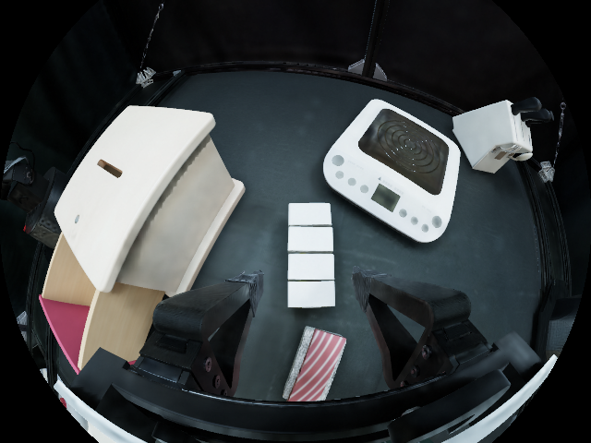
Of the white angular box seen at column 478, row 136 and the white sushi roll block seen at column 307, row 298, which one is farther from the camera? The white angular box.
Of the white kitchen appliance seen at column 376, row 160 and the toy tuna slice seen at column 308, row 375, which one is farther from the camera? The white kitchen appliance.
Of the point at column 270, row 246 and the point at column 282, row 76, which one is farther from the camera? The point at column 282, row 76.
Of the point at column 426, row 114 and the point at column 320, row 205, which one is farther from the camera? The point at column 426, row 114.
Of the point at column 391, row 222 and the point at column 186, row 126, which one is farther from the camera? The point at column 391, row 222.
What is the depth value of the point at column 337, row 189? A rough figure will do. 20 centimeters.
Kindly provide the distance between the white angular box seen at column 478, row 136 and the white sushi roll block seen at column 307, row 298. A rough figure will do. 35 centimeters.
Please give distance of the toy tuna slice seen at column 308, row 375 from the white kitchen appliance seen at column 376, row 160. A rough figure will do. 22 centimeters.
